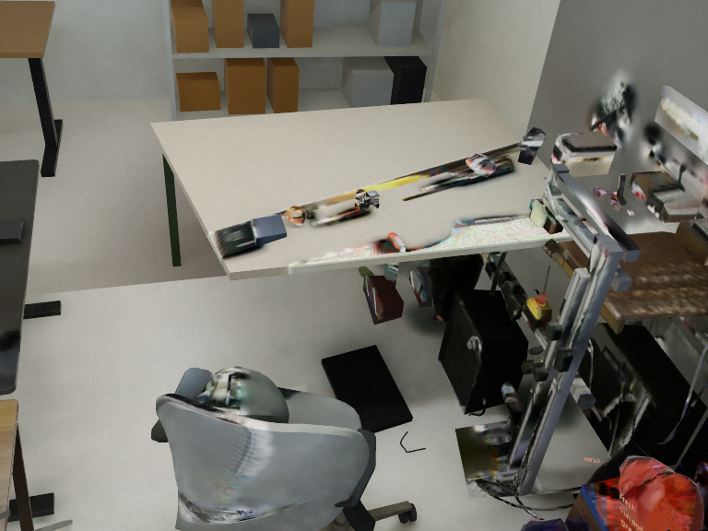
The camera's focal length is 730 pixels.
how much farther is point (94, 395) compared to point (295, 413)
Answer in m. 0.57 m
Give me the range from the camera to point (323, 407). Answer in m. 2.35 m
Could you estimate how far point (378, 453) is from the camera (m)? 2.79 m
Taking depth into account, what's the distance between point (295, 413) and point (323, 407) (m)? 0.09 m
